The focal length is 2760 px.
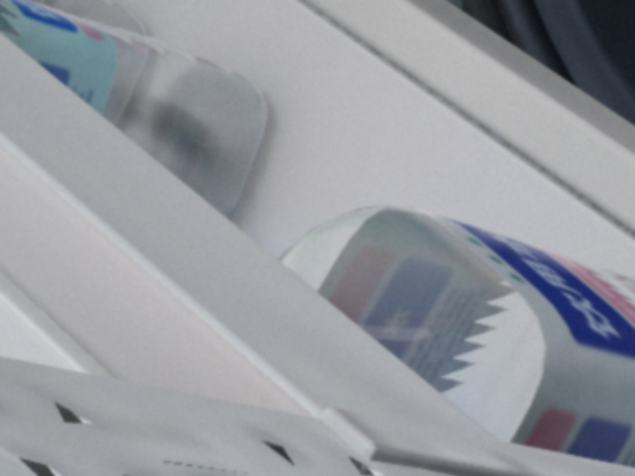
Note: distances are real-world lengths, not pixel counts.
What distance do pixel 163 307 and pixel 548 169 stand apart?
43.2cm

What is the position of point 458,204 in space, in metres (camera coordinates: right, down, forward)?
(0.046, -0.011, 0.895)

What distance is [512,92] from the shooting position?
0.888m

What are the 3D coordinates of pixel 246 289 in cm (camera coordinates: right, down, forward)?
(-1.2, 0.9, 47.7)

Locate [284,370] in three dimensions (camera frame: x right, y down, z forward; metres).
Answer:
(-0.005, 0.021, 0.441)

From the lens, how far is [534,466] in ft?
1.483

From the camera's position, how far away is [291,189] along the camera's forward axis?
37.30 inches

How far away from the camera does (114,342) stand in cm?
46.2

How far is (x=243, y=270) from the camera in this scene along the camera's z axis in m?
0.488

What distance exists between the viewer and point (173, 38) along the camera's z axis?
1002mm

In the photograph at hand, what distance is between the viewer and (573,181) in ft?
2.838

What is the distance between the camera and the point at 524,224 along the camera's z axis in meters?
0.874

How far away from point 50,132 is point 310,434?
0.119 meters

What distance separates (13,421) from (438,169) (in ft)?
1.811

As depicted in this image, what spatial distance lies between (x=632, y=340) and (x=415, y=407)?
24.0cm

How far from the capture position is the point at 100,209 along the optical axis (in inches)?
18.87
